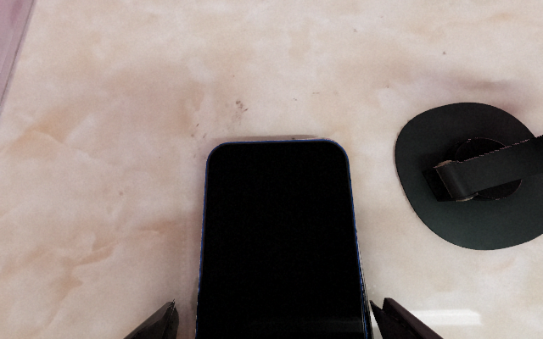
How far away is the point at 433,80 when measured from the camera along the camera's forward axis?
4.78 inches

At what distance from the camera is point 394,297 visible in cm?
9.6

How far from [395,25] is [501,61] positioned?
71 millimetres

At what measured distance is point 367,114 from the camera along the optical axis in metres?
0.118

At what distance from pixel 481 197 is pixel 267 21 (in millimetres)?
171

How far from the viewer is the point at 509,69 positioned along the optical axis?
0.121 metres

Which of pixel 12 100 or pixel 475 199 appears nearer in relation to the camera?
pixel 475 199

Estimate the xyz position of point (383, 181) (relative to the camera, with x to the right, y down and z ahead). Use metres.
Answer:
(0.065, 0.007, 0.109)

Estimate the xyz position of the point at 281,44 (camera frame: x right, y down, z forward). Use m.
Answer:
(0.007, -0.089, 0.133)

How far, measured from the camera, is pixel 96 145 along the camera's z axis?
12.2 centimetres

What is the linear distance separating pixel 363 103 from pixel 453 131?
5.4cm

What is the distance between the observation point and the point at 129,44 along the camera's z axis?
139mm

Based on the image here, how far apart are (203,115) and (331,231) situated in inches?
4.09

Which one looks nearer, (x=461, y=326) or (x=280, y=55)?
(x=461, y=326)

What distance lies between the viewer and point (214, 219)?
8.8 centimetres

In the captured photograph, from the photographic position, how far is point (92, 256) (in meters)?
0.107

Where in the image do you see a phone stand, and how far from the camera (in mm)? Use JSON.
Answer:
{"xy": [461, 187], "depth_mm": 91}

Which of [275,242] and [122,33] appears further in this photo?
[122,33]
